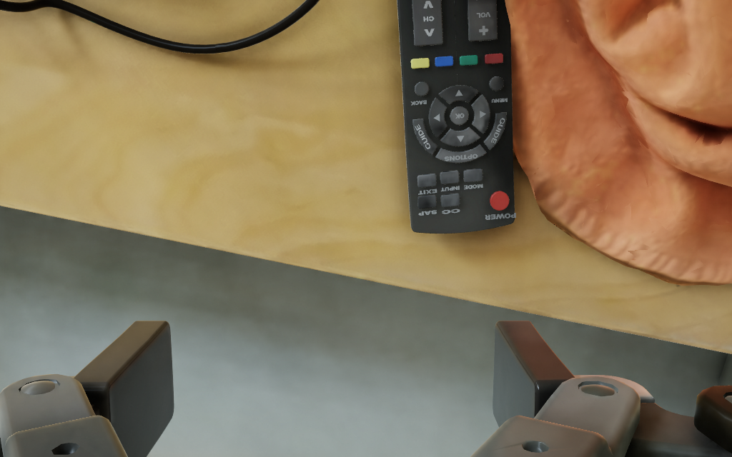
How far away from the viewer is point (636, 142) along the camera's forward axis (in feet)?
1.08

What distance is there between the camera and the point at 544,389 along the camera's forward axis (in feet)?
0.38

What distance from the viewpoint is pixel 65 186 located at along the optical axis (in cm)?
34.4

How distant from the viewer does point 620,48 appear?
281mm

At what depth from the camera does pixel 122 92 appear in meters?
0.34

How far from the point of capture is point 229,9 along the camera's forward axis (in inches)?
13.01

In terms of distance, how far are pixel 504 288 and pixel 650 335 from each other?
7.7cm

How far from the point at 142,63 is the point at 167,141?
1.44 inches

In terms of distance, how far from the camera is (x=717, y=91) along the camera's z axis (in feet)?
0.85

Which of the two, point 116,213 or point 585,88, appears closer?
point 585,88

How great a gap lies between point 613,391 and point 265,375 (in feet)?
1.72

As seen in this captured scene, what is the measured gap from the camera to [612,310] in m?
0.36

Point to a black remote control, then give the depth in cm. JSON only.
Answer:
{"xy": [432, 41], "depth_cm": 30.9}

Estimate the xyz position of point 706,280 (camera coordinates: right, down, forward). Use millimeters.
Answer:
(164, 25, 355)

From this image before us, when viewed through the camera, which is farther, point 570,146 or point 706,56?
point 570,146

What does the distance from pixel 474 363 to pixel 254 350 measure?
7.15 inches

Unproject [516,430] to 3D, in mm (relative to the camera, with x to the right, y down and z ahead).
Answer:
(17, 23, 84)

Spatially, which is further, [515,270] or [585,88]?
[515,270]
